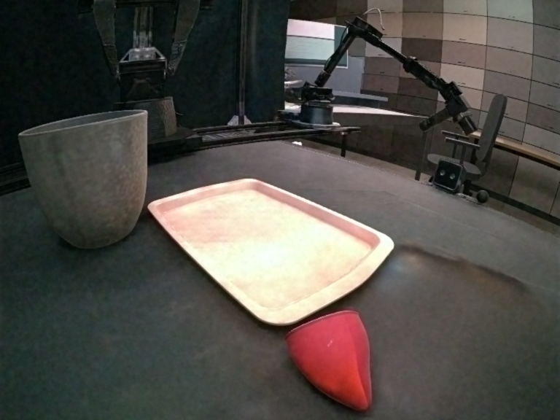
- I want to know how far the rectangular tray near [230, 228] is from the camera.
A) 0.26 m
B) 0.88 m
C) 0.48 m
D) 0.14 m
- A) 0.26 m
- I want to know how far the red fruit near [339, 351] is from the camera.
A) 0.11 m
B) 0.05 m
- A) 0.11 m
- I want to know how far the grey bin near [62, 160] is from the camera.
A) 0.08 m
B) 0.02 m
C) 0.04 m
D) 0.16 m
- D) 0.16 m
